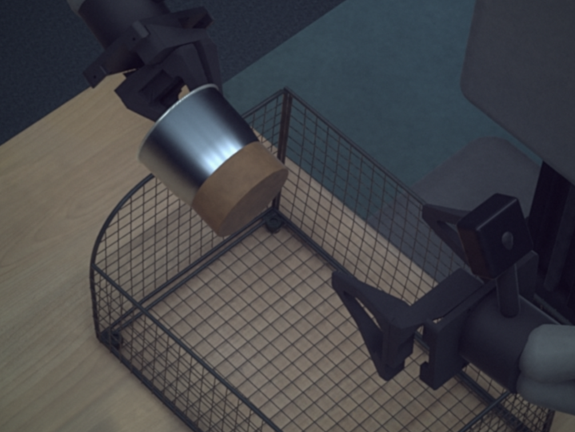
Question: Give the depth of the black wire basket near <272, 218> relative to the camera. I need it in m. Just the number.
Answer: 1.95

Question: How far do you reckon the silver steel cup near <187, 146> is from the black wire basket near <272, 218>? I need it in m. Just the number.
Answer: 0.33

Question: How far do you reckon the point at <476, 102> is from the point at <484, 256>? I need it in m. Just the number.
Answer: 0.56

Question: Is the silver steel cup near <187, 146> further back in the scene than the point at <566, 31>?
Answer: No.

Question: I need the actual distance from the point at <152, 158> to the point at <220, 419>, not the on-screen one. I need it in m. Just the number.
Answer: 0.24

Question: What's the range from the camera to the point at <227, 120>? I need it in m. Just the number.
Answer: 1.63

